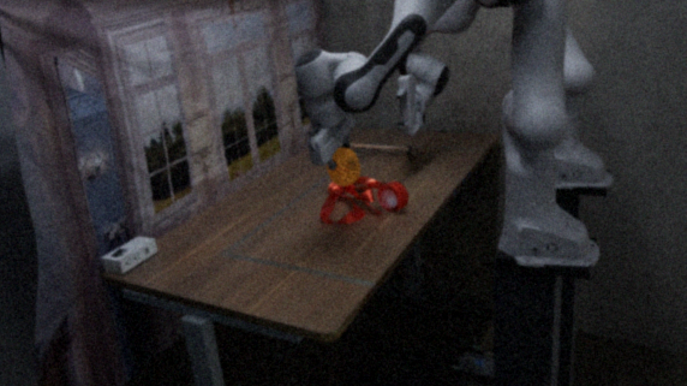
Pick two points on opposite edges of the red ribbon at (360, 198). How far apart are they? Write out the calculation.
Actual size ≈ 28.2 cm
Endpoints: (321, 207), (405, 188)
Apparent size = √((405 − 321)² + (207 − 188)²) = 86 px
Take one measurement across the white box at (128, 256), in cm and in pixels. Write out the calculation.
Actual size ≈ 15.6 cm
Endpoints: (105, 270), (155, 240)
Apparent size = √((155 − 105)² + (270 − 240)²) = 58 px
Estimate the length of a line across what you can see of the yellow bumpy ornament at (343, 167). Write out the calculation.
Actual size ≈ 10.0 cm
Endpoints: (343, 147), (343, 186)
Apparent size = 186 − 147 = 39 px
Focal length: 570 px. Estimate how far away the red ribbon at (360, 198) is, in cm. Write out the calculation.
Depth = focal length × actual size / apparent size = 570 × 28.2 / 86 = 186.9 cm
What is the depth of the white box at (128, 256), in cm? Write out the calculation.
Depth = focal length × actual size / apparent size = 570 × 15.6 / 58 = 153.3 cm
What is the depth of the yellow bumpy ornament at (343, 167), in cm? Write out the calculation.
Depth = focal length × actual size / apparent size = 570 × 10.0 / 39 = 146.2 cm
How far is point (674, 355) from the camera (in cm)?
225.7
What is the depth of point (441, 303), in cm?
272.1
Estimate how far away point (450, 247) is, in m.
2.649
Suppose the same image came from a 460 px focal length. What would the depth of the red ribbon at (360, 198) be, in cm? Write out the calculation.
Depth = focal length × actual size / apparent size = 460 × 28.2 / 86 = 150.8 cm
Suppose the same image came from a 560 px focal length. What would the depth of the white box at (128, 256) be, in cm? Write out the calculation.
Depth = focal length × actual size / apparent size = 560 × 15.6 / 58 = 150.6 cm
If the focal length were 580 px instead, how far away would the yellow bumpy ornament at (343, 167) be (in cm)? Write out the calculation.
Depth = focal length × actual size / apparent size = 580 × 10.0 / 39 = 148.7 cm
